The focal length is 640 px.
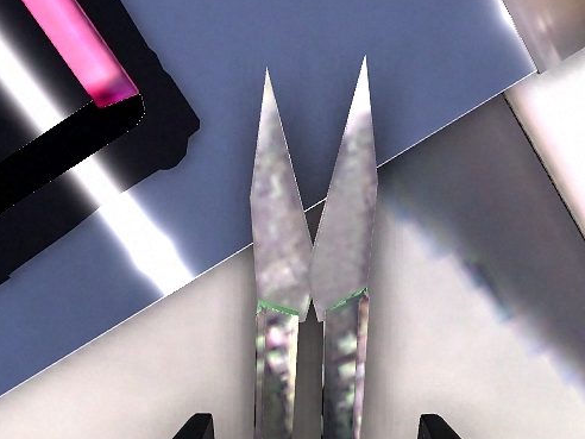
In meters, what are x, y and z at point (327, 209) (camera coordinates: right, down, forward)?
(0.006, -0.001, 0.102)

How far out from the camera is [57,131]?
0.343 feet

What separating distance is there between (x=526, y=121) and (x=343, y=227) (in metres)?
0.04

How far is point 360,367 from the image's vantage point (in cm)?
10.6

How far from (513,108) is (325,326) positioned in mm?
48

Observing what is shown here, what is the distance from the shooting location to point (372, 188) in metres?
0.10

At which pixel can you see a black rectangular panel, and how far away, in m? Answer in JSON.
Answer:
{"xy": [50, 164], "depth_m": 0.106}

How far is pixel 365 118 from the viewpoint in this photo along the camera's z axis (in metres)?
0.10

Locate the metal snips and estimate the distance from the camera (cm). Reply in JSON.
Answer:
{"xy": [276, 188], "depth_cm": 10.2}

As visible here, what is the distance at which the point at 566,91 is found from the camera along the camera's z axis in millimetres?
104

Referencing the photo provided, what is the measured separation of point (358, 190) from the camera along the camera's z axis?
0.10 m

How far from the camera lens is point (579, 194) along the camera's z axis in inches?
4.28

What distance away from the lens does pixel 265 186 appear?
0.334ft

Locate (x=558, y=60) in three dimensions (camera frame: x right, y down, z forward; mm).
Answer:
(42, -25, 100)

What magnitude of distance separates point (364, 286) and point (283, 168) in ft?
0.08

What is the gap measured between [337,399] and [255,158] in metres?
0.04
